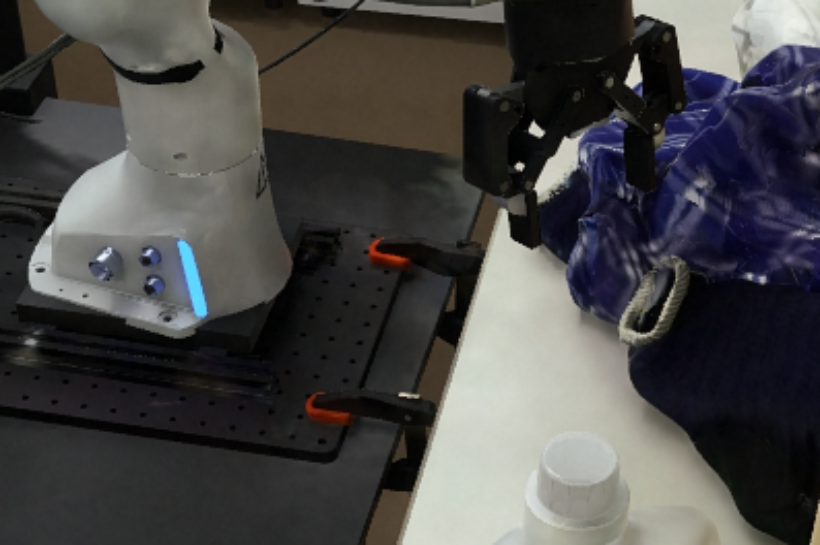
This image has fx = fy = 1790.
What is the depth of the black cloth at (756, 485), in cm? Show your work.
Real span ≈ 5.7 cm
Edge pixels: (742, 515), (776, 448)
Span in the image = √((776 − 742)² + (515 − 448)²) = 75 px
Depth = focal length × real span / span in the image = 1790 × 5.7 / 75 = 136.0 cm
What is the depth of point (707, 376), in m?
1.386
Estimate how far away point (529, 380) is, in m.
1.465
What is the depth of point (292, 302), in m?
1.599
